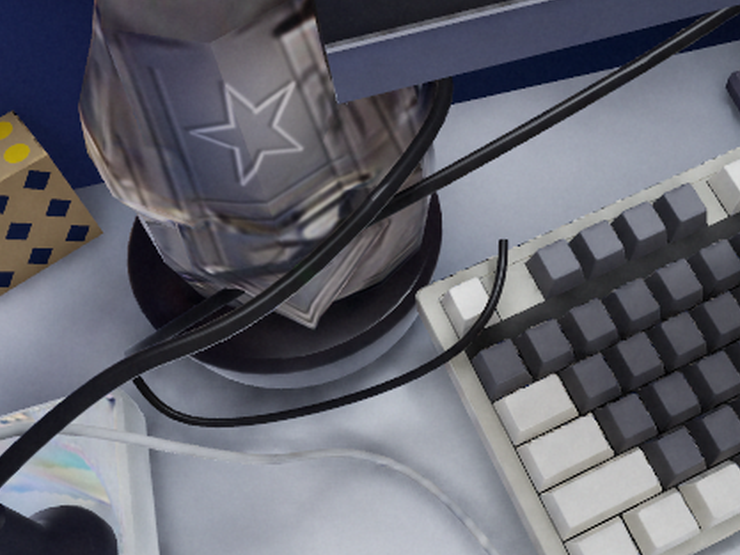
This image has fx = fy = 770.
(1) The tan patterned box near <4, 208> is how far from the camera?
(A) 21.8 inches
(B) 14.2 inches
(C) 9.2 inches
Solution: B
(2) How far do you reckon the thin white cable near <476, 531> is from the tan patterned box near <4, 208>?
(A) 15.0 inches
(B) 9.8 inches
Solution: B
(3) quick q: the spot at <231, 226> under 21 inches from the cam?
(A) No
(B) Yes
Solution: B
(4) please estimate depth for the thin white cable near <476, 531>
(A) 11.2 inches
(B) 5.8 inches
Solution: A
